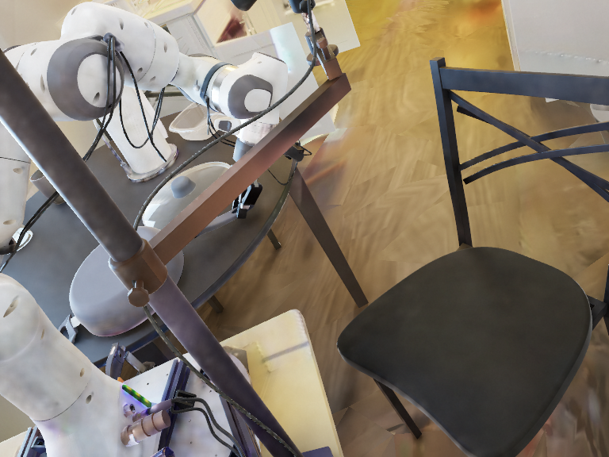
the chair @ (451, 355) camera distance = 1.16 m.
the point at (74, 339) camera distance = 1.22 m.
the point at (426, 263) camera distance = 2.04 m.
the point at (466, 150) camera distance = 2.42 m.
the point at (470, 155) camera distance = 2.38 m.
